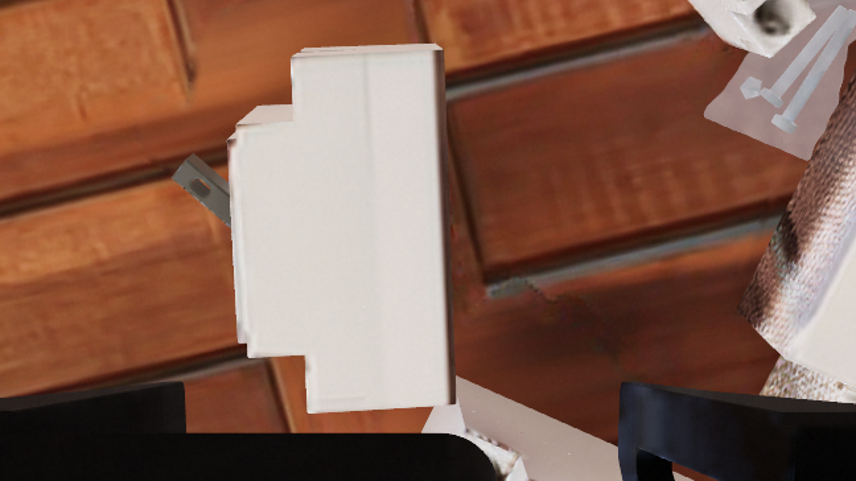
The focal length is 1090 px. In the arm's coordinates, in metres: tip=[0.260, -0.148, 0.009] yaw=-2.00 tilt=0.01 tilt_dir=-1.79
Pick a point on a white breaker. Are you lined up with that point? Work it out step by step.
White breaker: pixel (321, 275)
Where the gripper would land: (401, 317)
Offset right in the picture ≈ -0.017 m
Offset up in the picture ≈ 0.009 m
Picture right, in the arm's axes = (cos(yaw), sin(yaw)) = (cos(-2.00), sin(-2.00)) = (-0.416, -0.909)
Picture up, in the arm's axes = (-sin(yaw), cos(yaw)) = (0.909, -0.416)
Move = offset right × picture right + offset up × picture up = -0.017 × (-0.416, -0.909) + 0.009 × (0.909, -0.416) = (0.015, 0.012) m
Target = tip + move = (0.260, -0.148) + (0.015, 0.012) = (0.275, -0.136) m
Distance to move = √(0.015² + 0.012²) = 0.019 m
Lined up (within 0.02 m)? 0.019 < 0.02, so yes
